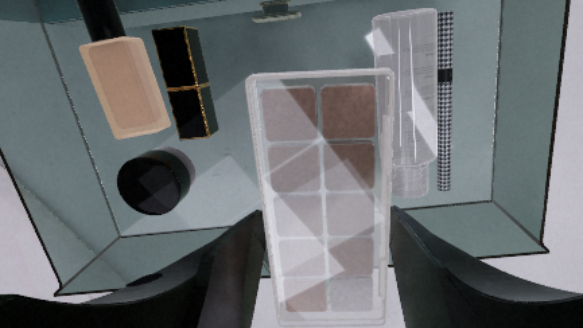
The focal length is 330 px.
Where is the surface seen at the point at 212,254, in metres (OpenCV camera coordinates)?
(-0.020, 0.023, 0.087)

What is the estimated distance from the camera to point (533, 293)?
0.056 metres

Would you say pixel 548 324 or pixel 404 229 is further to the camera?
pixel 404 229

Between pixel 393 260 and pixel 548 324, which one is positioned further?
pixel 393 260

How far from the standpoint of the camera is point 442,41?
0.212m

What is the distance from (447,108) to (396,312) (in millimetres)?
293

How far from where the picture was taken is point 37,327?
44mm

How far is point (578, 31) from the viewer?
0.922 feet

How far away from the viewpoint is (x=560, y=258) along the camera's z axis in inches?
14.02

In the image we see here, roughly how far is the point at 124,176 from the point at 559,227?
1.437 ft

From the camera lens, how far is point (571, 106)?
30.2cm

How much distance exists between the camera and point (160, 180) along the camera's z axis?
0.241m

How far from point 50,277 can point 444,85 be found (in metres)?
0.491

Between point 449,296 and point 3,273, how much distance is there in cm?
53.9

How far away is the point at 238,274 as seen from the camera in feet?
0.375

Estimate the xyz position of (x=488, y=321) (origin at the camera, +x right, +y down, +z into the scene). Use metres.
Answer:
(0.036, 0.029, 0.056)

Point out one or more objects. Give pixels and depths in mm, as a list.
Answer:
- tan foundation bottle (129,100): 237 mm
- clear eyeshadow palette (325,221): 140 mm
